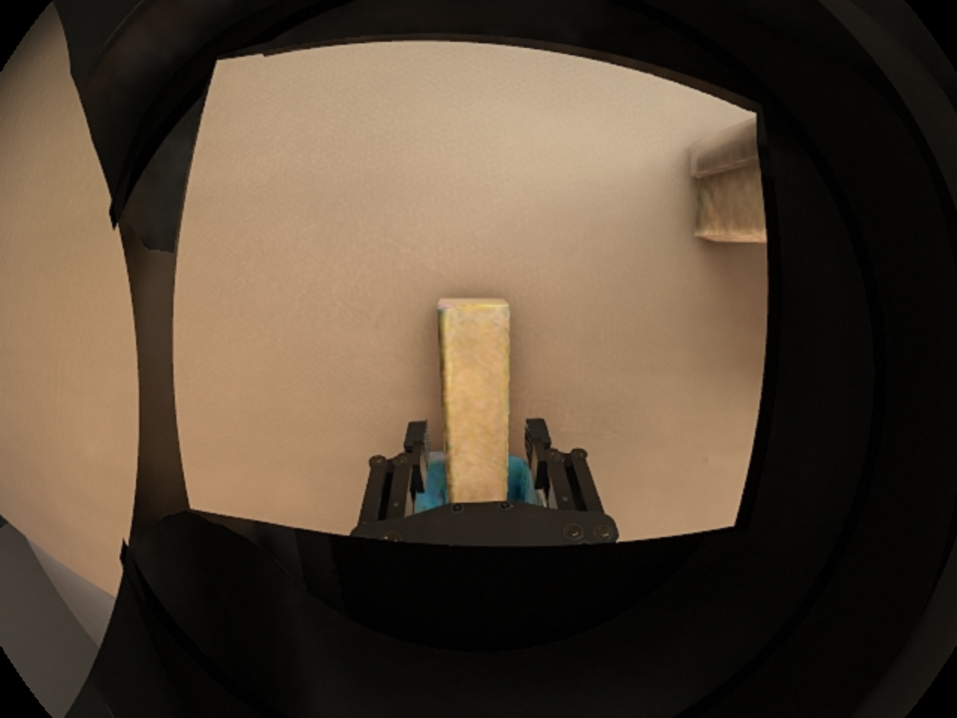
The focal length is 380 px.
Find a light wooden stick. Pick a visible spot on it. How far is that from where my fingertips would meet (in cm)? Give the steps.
Where the fingertips would meet: pixel (477, 430), depth ≈ 18.1 cm
Light wooden stick: pixel (459, 344), depth ≈ 17.7 cm
Ahead = object depth - fingertip depth = 17.7 - 18.1 = -0.4 cm
Right of the fingertips ≈ -0.8 cm
Down from the fingertips ≈ -4.1 cm
Straight-line distance = √(ahead² + right² + down²) = √((-0.4)² + (-0.8)² + (-4.1)²) = 4.2 cm
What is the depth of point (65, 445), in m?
0.223
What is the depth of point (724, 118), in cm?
17.6
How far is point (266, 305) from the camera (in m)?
0.200
